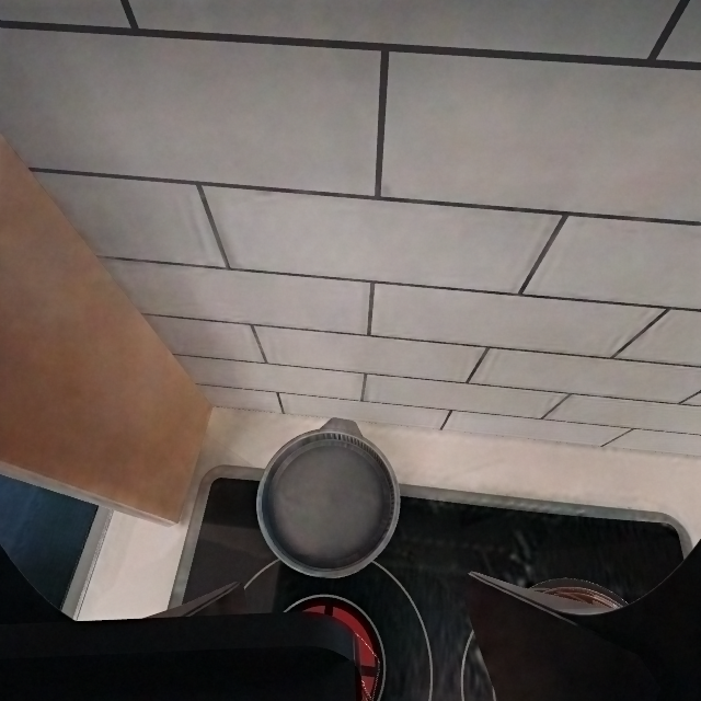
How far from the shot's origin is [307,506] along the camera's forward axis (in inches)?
8.36

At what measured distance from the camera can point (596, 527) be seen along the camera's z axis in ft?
0.823

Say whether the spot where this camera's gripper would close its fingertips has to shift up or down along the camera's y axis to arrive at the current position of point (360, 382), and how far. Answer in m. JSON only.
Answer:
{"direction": "up", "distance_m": 0.062}

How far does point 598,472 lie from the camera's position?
0.269 meters

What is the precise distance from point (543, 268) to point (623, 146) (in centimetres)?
4.4

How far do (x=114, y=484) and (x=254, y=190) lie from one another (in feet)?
0.456

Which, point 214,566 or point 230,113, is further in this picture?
point 214,566

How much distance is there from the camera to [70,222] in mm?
143

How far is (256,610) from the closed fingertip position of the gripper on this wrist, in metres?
0.112

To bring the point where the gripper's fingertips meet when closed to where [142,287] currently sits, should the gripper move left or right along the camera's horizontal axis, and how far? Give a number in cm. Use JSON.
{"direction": "left", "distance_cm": 8.1}

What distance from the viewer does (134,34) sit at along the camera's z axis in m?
0.090

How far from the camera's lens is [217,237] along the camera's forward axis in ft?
0.464

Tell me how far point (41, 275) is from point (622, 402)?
0.799ft

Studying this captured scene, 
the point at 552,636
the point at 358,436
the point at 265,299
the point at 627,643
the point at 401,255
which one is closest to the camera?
the point at 627,643

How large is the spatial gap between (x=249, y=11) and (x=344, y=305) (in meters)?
0.098

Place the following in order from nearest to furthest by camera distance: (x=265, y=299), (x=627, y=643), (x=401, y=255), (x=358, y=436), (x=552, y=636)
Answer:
1. (x=627, y=643)
2. (x=552, y=636)
3. (x=401, y=255)
4. (x=265, y=299)
5. (x=358, y=436)

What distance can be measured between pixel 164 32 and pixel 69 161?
52 mm

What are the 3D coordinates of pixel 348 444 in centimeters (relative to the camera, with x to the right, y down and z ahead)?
(-0.1, 4.7, 22.6)

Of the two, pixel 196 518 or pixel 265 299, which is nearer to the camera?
pixel 265 299

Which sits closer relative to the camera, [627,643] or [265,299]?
[627,643]

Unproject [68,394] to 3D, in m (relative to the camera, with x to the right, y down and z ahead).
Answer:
(-0.096, 0.015, 0.152)

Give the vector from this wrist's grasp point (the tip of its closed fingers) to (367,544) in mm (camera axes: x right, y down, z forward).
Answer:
(6, 10, 56)

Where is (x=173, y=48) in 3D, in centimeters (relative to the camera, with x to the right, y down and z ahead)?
(-3.6, -6.1, 9.1)

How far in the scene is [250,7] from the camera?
0.273ft

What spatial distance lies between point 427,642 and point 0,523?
34.7cm

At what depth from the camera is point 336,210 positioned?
0.126 metres

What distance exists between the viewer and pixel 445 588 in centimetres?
23.7
